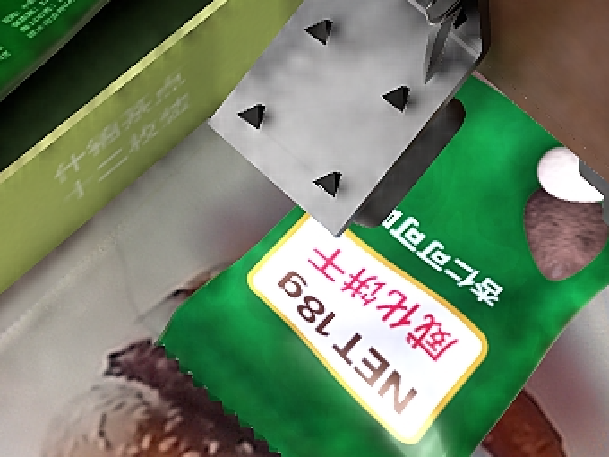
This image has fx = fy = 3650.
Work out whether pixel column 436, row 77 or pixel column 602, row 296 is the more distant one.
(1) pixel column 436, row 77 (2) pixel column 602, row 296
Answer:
2
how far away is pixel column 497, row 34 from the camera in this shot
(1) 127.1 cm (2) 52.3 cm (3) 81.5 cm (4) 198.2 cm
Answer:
2
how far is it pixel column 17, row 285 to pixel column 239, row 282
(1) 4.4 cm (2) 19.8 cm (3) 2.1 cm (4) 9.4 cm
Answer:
4
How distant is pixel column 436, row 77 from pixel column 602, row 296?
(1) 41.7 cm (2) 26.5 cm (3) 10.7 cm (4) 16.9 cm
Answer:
4
